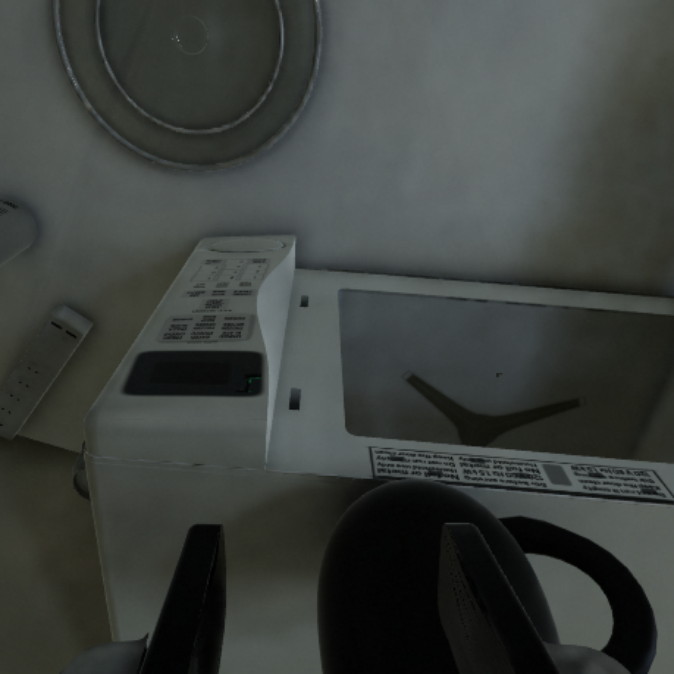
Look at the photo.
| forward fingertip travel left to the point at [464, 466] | 185 millimeters |
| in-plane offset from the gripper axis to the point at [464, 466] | right 90 millimeters; down 67 millimeters |
